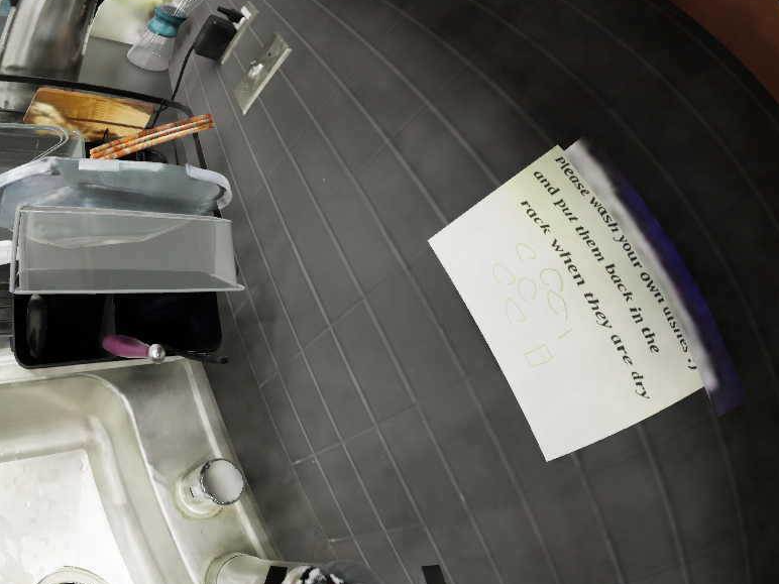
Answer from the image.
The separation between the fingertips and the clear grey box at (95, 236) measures 23.0 cm.
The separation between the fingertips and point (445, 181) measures 25.3 cm.
